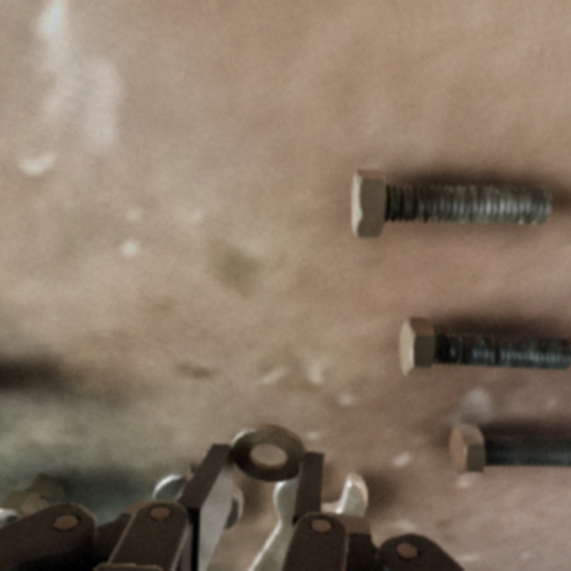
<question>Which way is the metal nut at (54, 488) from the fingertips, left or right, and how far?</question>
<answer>left by 8.4cm</answer>
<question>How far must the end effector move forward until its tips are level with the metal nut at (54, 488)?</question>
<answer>about 2.5cm</answer>
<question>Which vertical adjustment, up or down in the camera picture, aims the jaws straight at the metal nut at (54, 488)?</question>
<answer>down</answer>
